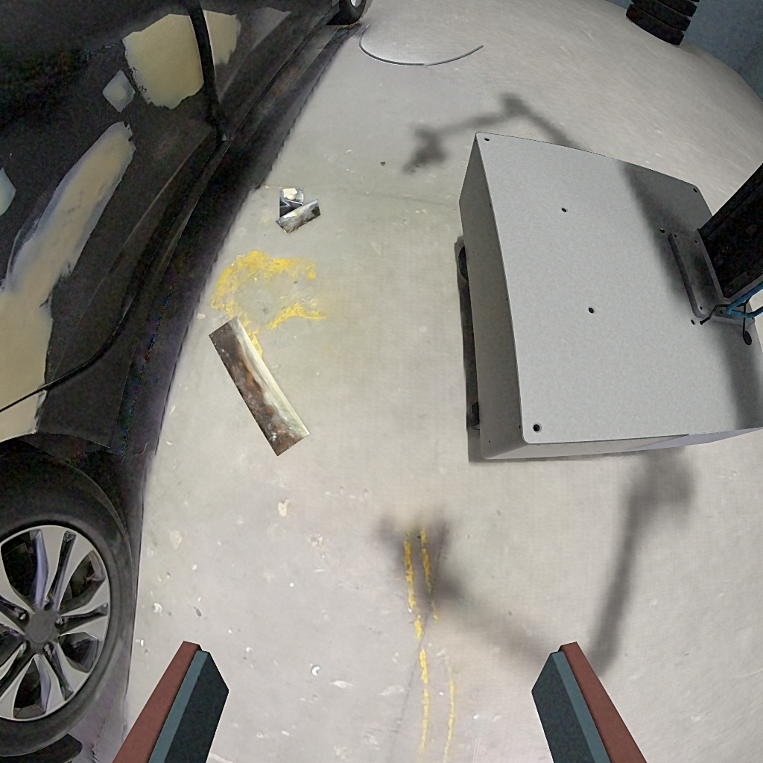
the point at (568, 370) lateral position vs fingertips:
0.240 m to the right
forward gap from the fingertips along the gripper's axis to the point at (548, 444):
0.327 m
the point at (537, 404) observed depth:
0.432 m
the point at (548, 444) L/R of the jaws:
Right
hand lateral shift for the point at (537, 404):
0.190 m to the right
